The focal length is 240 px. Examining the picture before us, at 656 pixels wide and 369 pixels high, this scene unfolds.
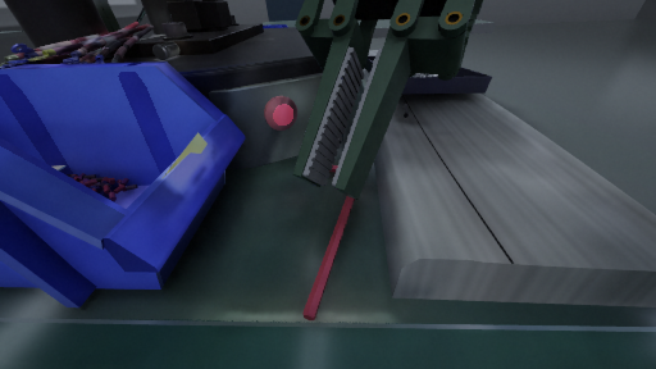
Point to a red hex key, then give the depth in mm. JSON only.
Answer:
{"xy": [318, 283], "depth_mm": 119}

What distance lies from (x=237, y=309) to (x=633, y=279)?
0.17m

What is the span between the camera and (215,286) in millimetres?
128

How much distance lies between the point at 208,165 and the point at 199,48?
0.15 metres

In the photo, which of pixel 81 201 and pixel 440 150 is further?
pixel 440 150

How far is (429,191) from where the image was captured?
13.9cm

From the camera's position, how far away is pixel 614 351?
0.10 m

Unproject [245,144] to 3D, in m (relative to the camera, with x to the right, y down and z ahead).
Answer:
(-0.069, -0.034, 0.203)

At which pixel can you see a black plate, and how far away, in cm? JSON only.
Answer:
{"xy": [208, 27], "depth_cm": 28.8}

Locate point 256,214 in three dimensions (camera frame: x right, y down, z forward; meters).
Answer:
(-0.049, 0.021, 0.170)

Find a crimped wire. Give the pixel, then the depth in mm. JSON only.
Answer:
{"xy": [62, 50], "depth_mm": 174}

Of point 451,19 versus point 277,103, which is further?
point 277,103

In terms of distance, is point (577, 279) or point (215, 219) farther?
point (215, 219)

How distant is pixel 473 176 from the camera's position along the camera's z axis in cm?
15.5

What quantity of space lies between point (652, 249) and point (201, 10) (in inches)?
15.85

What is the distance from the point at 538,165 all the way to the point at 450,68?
0.334 feet

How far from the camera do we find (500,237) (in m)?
0.11

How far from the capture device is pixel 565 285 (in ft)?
0.35

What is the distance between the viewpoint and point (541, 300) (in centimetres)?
11.2

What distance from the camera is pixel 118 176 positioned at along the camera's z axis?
0.19 meters

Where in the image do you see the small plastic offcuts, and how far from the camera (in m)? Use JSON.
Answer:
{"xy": [94, 183], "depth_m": 0.183}
